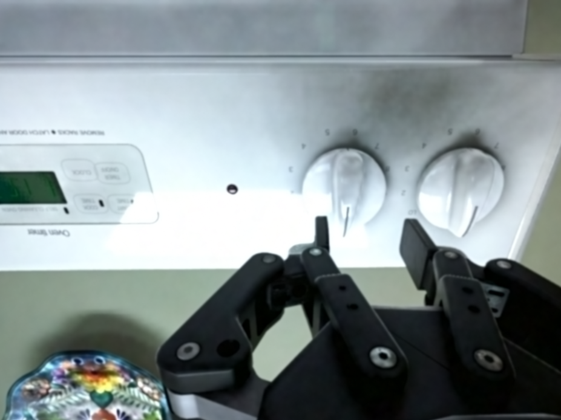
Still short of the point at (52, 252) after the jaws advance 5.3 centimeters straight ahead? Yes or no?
no
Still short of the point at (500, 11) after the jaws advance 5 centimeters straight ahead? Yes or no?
yes
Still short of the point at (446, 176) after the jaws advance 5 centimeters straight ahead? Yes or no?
no
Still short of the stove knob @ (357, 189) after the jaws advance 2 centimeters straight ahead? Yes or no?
no
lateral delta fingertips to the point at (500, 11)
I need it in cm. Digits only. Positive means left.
-10.3
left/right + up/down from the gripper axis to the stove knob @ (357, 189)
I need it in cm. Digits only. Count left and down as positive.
0.3, -2.2
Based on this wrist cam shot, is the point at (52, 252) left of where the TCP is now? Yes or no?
yes
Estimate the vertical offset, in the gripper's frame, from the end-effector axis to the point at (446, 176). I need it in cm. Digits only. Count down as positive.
-2.5
